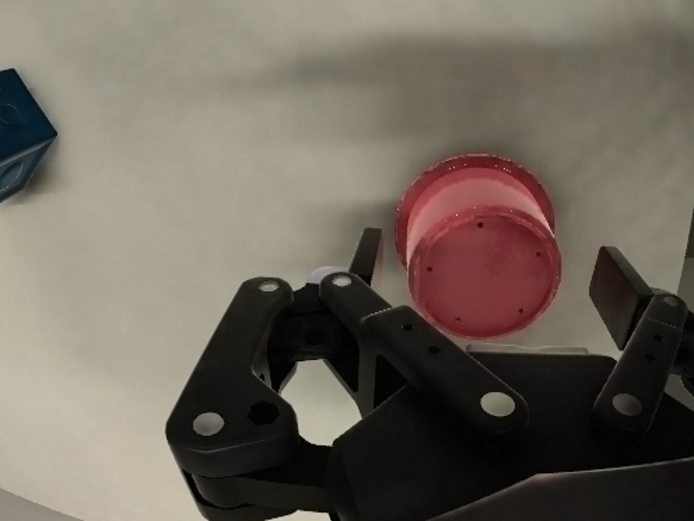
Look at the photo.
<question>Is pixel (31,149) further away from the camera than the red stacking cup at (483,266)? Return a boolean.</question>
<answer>true</answer>
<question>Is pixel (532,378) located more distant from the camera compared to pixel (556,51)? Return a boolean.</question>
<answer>false</answer>
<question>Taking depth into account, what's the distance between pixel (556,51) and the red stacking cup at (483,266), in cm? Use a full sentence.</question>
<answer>The distance of pixel (556,51) from the red stacking cup at (483,266) is about 10.0 centimeters.</answer>
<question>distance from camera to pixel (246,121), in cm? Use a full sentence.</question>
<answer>The depth at pixel (246,121) is 20.0 centimeters.</answer>
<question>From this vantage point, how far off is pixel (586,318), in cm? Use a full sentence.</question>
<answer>The z-distance from the camera to pixel (586,318) is 22.2 centimeters.</answer>
